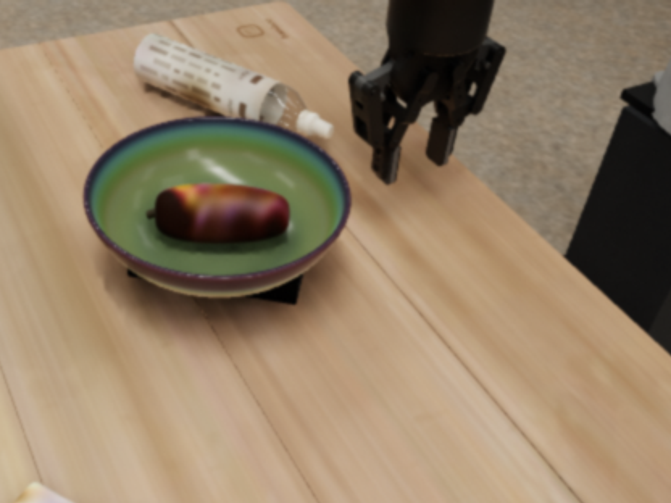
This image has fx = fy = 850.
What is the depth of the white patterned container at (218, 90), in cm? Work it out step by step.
True size ≈ 4.7 cm
Edge pixels: (212, 109), (230, 62)
Size in pixels = sqrt((230 - 212)^2 + (109 - 62)^2) = 50 px
Depth = focal length * true size / size in pixels = 850 * 4.7 / 50 = 79.9 cm
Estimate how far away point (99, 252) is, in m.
0.697
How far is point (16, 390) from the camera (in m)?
0.590
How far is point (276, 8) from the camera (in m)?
1.026
